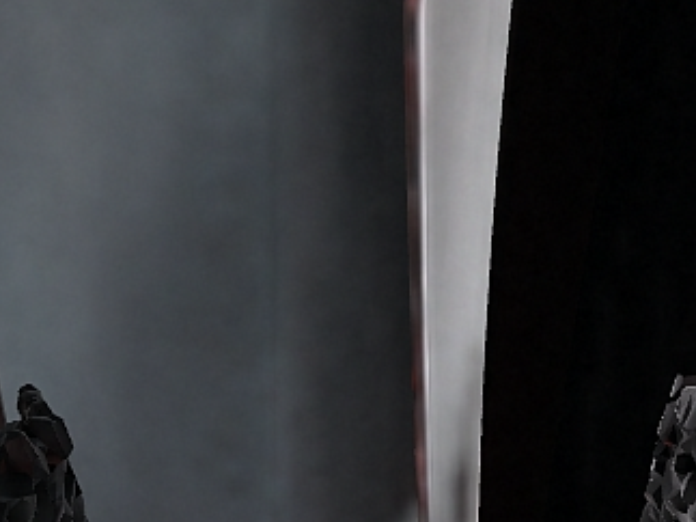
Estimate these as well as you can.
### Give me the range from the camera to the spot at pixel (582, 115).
488 millimetres

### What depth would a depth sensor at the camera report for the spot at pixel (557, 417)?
579 millimetres

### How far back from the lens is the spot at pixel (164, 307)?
113 millimetres

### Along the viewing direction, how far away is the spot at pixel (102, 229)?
109 millimetres

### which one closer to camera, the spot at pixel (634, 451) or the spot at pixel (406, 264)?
the spot at pixel (406, 264)

